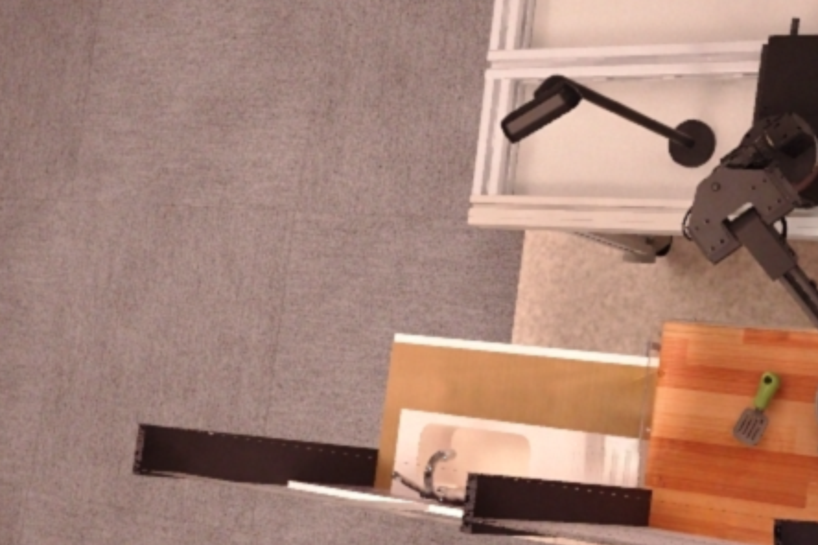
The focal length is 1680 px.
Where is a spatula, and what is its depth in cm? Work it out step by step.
Location: (765, 394)
Edge pixels: (743, 441), (777, 373)
Size in pixels = √((777 − 743)² + (441 − 373)²) = 76 px
True size ≈ 8.9 cm
Depth = focal length × true size / size in pixels = 1680 × 8.9 / 76 = 196.7 cm
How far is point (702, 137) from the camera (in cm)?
205.5
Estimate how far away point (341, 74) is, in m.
3.06
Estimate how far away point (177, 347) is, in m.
3.21
